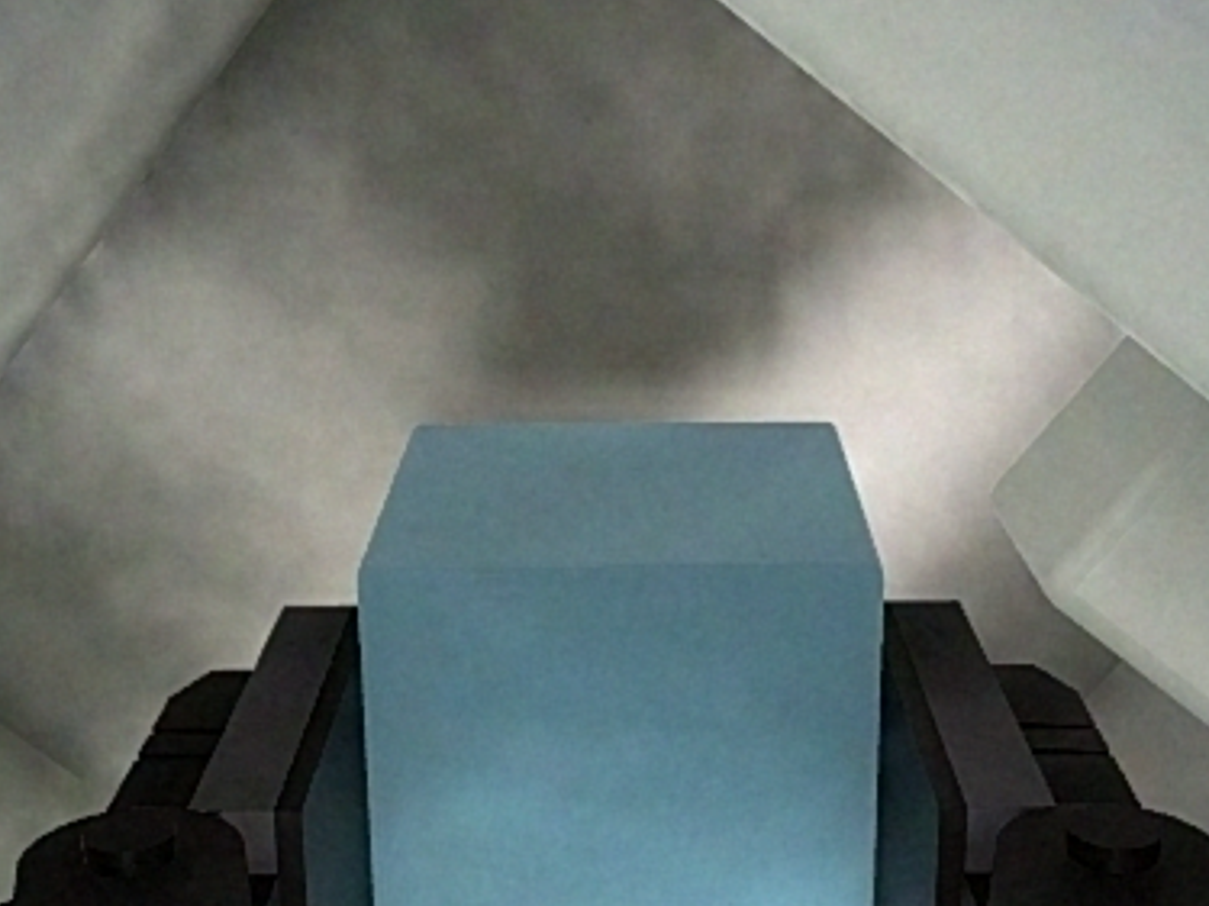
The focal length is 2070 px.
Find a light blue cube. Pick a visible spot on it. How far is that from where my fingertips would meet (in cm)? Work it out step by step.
Where the fingertips would meet: pixel (621, 757), depth ≈ 15.0 cm
Light blue cube: pixel (720, 607), depth ≈ 13.9 cm
Ahead = object depth − fingertip depth = 13.9 − 15.0 = -1.1 cm
Right of the fingertips ≈ 0.6 cm
Down from the fingertips ≈ -1.1 cm
Total distance = √(ahead² + right² + down²) = √((-1.1)² + 0.6² + (-1.1)²) = 1.7 cm
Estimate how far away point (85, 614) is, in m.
0.252
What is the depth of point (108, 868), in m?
0.108
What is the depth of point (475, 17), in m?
0.230
